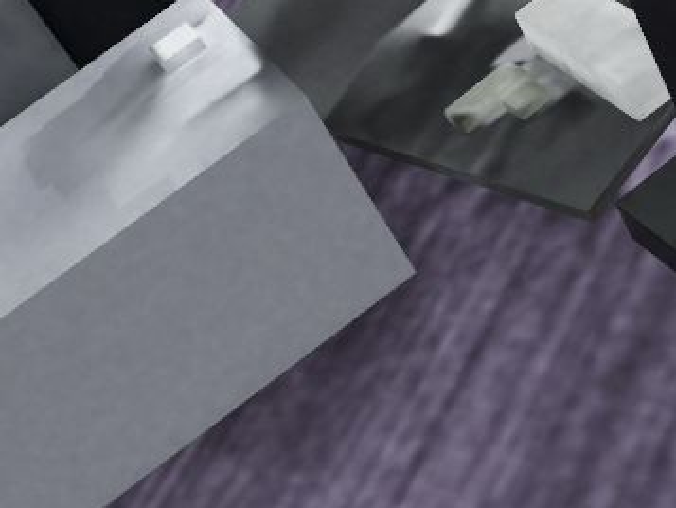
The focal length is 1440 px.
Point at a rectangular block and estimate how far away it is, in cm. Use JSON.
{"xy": [603, 65], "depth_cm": 85.6}
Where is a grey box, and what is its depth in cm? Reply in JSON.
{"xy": [146, 279], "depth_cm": 79.1}
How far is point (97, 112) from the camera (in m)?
0.87
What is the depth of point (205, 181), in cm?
78.1
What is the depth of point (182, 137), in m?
0.81
